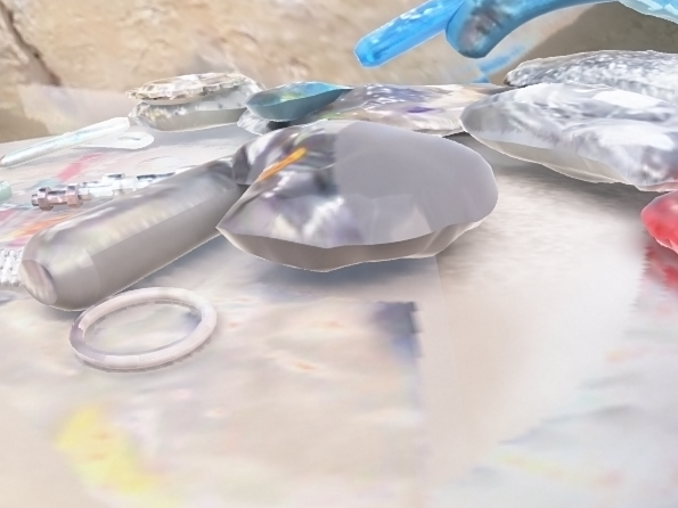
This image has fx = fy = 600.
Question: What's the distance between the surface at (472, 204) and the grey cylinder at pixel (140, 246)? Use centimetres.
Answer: 9.4cm

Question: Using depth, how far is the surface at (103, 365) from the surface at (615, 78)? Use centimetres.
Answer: Around 32.2cm.

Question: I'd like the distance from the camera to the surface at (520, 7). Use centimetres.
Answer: Somewhere near 35.2cm.

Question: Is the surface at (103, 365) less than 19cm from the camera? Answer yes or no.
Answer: Yes.

